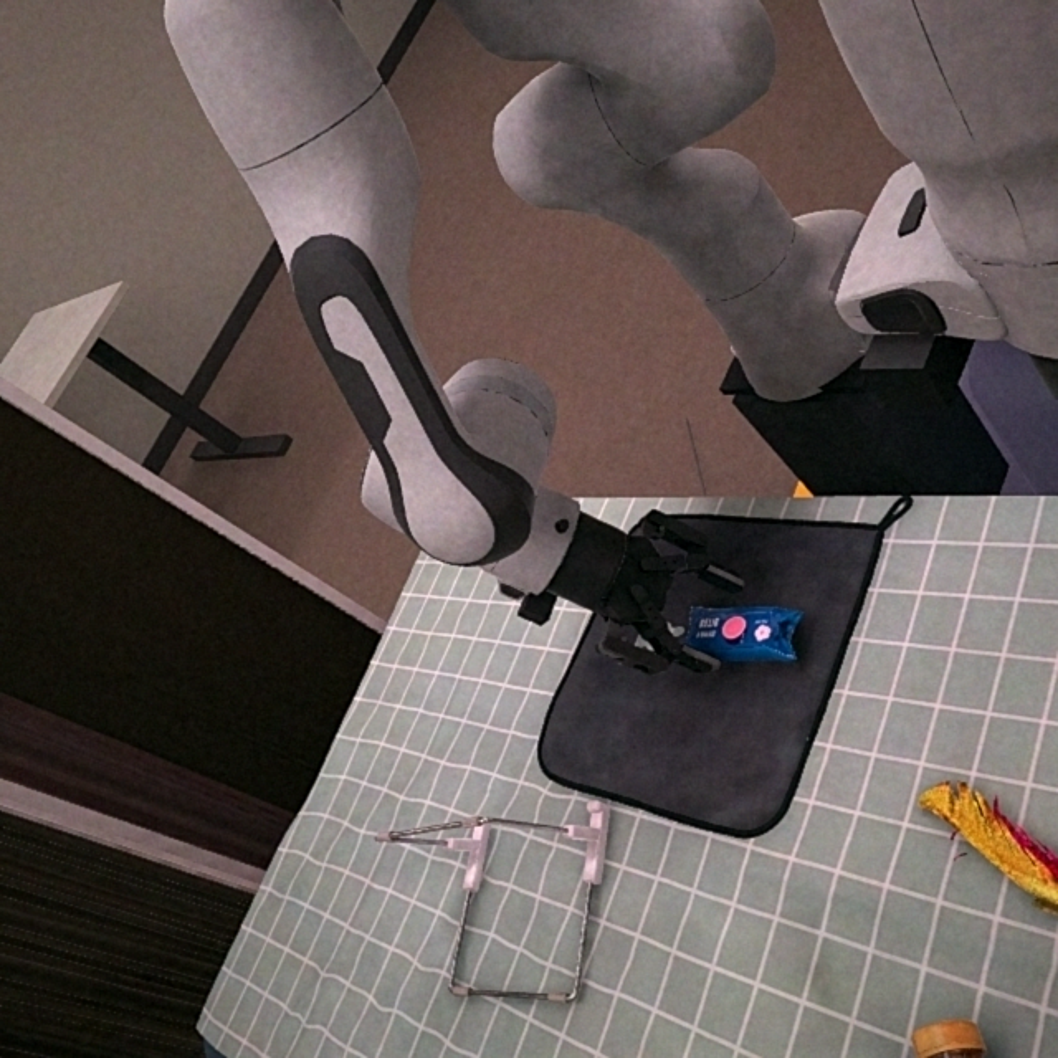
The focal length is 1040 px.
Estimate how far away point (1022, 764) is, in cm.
72.3
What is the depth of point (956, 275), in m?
0.33
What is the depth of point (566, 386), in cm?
265.2
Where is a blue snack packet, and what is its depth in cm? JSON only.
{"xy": [759, 638], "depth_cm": 87.1}
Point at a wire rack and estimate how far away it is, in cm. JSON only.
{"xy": [594, 873], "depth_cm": 88.8}
